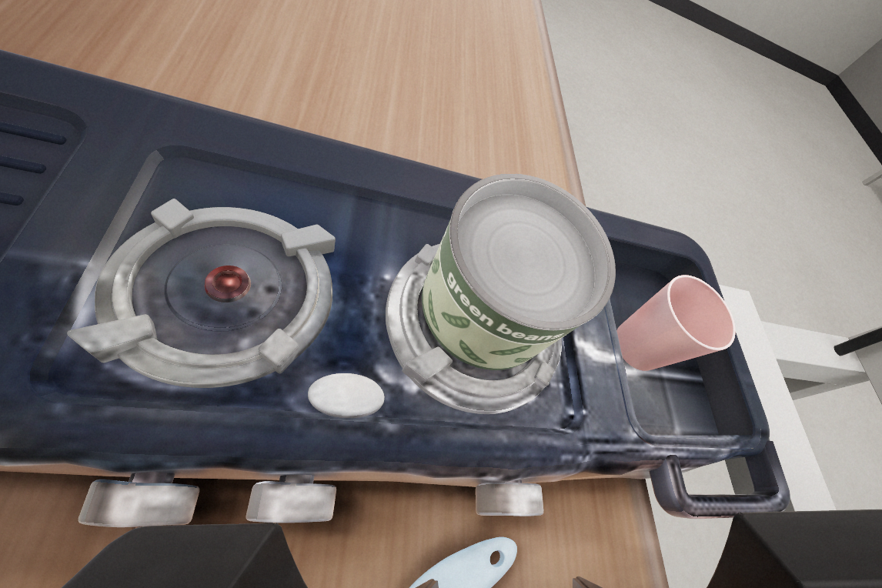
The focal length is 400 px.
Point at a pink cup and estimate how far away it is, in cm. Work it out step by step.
Pixel: (697, 332)
Edge pixels: (663, 287), (684, 360)
Apparent span = √((684 - 663)² + (360 - 287)²) = 76 px
True span ≈ 4.1 cm
Depth = focal length · true span / apparent span = 400 · 4.1 / 76 = 21.6 cm
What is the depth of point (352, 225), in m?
0.19
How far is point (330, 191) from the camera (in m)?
0.20
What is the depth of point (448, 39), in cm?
37.3
